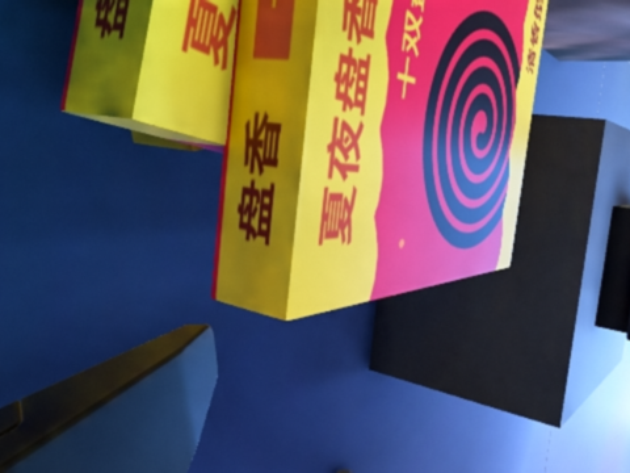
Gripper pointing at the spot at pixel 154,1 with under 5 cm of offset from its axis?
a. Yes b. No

b

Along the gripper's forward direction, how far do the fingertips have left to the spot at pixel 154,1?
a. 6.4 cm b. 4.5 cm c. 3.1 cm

c

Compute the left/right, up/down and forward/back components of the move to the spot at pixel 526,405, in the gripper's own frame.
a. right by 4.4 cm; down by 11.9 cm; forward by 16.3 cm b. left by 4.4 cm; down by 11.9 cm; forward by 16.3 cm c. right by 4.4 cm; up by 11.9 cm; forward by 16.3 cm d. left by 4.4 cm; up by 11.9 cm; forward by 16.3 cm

a

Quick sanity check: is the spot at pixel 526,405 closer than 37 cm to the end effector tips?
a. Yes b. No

a

